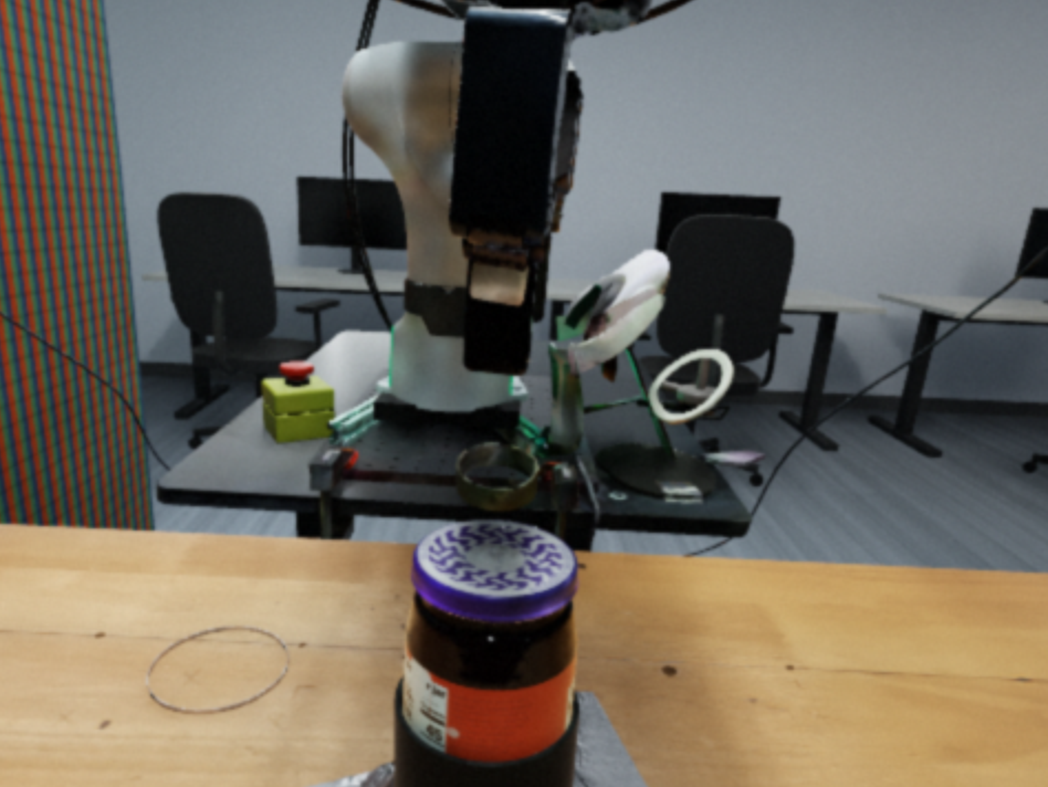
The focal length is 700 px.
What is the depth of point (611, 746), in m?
0.37
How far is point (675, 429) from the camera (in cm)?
95.1
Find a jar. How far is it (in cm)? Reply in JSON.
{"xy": [465, 679], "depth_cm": 25.9}
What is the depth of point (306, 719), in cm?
38.0
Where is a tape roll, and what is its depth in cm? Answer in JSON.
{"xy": [507, 452], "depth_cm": 73.5}
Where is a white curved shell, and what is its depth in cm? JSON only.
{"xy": [620, 297], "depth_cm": 68.9}
